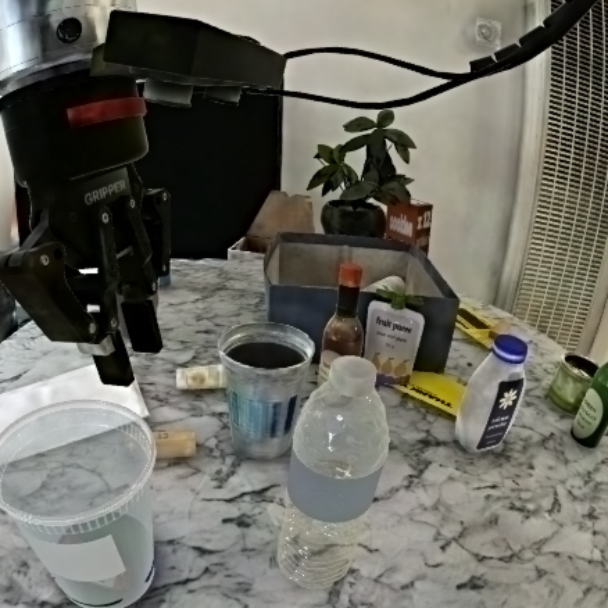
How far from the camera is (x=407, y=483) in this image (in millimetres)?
427

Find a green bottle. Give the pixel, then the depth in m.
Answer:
(598,418), 0.477 m

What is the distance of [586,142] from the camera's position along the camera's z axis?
1232 mm

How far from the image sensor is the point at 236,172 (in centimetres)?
125.4

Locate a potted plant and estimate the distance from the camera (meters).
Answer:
[369,224], 1.147 meters

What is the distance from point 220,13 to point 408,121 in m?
0.729

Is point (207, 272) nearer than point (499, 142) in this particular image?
Yes

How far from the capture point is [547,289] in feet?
4.721

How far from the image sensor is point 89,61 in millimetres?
169

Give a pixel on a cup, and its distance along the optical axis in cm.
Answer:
[274,371], 38.1 cm

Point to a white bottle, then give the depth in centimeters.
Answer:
(483, 417), 45.0 centimeters

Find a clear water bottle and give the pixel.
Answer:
[325,436]

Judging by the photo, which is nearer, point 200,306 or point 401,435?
point 401,435

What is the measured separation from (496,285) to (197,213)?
112.4cm

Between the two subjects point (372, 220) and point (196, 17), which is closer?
point (372, 220)

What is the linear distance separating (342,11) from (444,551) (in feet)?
4.942

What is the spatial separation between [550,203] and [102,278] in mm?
1511

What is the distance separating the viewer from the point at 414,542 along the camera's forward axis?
356mm

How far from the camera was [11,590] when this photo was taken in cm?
24.4

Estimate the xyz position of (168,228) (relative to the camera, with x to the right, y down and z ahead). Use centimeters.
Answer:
(-8.8, -5.1, 27.9)

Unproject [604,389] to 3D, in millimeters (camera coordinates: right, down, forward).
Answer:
(388, 92, 467)

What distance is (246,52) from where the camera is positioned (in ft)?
0.556
